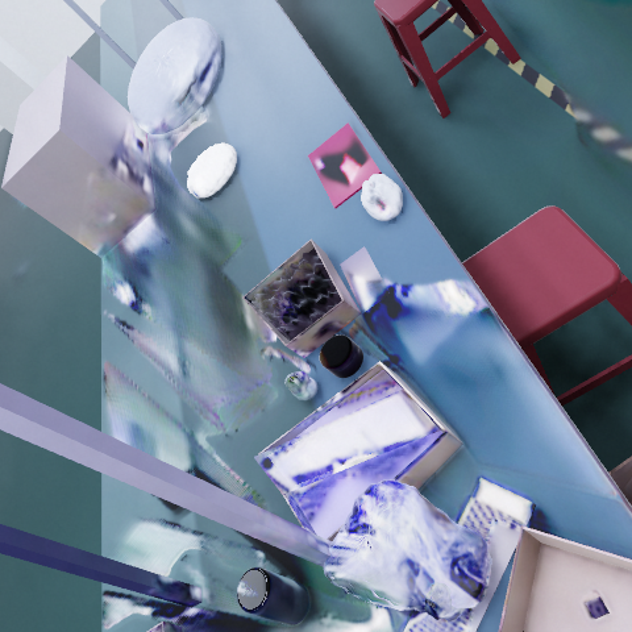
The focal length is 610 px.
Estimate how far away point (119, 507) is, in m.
1.479
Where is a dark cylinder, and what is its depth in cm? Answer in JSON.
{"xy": [286, 601], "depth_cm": 98.7}
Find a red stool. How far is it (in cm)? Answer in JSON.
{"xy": [526, 273], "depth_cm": 134.9}
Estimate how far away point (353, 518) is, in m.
0.935
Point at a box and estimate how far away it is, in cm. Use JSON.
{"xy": [299, 320], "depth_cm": 133.9}
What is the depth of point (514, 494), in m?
0.909
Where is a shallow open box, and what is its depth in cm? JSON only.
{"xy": [450, 441], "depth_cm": 97.3}
